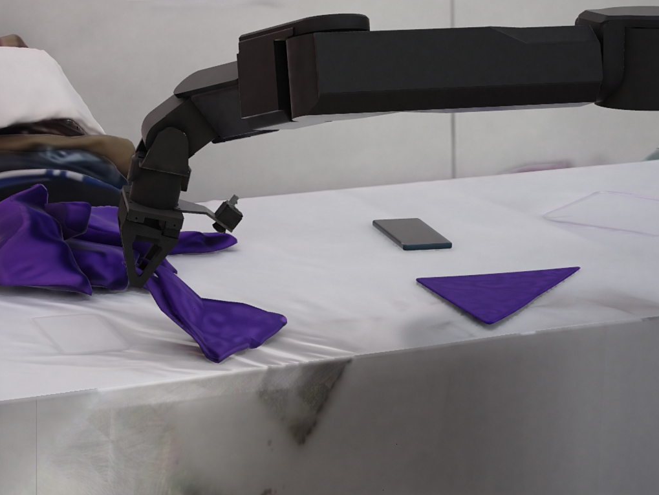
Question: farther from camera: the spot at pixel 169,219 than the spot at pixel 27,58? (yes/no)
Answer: No

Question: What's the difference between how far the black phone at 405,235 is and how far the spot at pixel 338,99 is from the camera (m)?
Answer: 0.85 m

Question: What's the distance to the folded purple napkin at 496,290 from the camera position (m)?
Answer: 3.10 m

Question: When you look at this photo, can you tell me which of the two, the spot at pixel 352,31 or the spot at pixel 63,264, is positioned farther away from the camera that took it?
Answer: The spot at pixel 63,264

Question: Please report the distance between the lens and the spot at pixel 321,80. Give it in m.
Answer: 2.50 m

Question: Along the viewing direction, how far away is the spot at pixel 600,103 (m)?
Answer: 2.64 m

